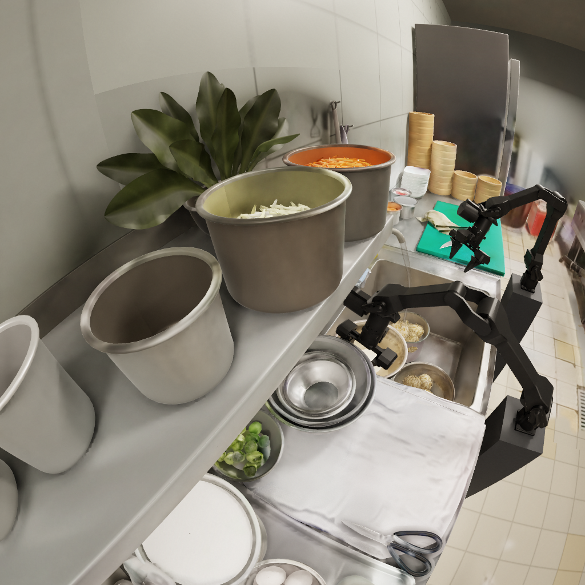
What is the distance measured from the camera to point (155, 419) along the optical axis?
20.8 cm

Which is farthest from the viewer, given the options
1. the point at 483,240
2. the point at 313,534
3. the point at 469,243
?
the point at 483,240

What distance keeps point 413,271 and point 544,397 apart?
704 mm

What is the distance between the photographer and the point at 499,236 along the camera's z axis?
1128mm

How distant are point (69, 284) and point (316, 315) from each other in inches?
12.99

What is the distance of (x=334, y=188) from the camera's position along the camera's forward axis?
11.83 inches

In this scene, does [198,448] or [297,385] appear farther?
[297,385]

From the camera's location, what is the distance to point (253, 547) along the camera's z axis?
338mm

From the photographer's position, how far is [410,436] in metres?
0.565

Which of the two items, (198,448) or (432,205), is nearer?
(198,448)

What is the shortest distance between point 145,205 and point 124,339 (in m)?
0.165

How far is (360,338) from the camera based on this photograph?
30.45 inches

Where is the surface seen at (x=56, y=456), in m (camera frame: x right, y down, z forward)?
(-0.186, 0.129, 0.148)

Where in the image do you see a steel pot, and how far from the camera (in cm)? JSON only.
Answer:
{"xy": [149, 317], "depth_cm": 26.8}

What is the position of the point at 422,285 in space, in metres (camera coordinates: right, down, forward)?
(0.514, -0.028, 1.071)

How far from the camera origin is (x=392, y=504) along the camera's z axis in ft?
1.488

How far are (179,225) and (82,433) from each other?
35.8 centimetres

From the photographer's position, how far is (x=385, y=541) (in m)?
0.389
